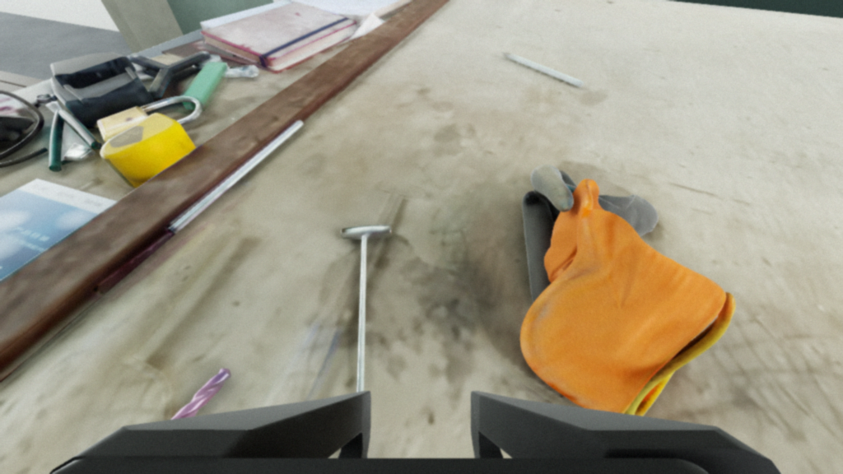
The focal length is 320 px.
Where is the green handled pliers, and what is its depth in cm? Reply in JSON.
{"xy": [67, 148], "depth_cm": 32.0}
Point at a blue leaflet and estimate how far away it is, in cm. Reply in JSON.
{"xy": [62, 207], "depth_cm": 25.6}
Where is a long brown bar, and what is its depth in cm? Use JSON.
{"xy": [152, 210], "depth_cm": 24.8}
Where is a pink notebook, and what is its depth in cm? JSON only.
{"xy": [309, 28], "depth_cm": 52.5}
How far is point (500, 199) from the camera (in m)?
0.28
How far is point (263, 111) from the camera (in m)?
0.35
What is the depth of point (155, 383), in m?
0.18
